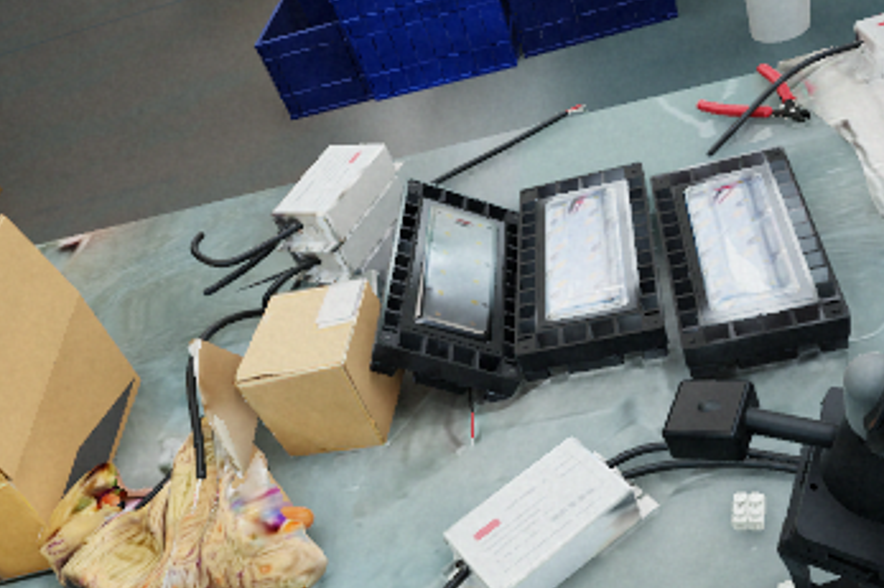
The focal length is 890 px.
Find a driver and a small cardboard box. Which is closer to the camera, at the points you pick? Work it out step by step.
Driver: at (312, 210), depth ≈ 88.1 cm
Small cardboard box: at (319, 355), depth ≈ 73.1 cm
Depths: 73.1 < 88.1
Answer: small cardboard box
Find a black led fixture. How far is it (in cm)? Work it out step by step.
Position in the image: (574, 314)
Opposite edges: (517, 281), (656, 261)
Size in pixels = √((656 - 517)² + (281 - 261)²) = 140 px
True size ≈ 13.0 cm
Distance from the camera = focal length × true size / size in pixels = 890 × 13.0 / 140 = 82.6 cm
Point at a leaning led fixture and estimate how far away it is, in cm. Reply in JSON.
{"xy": [454, 240], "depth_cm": 85.9}
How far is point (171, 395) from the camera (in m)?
0.929
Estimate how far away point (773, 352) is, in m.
0.703
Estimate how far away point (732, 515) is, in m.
0.632
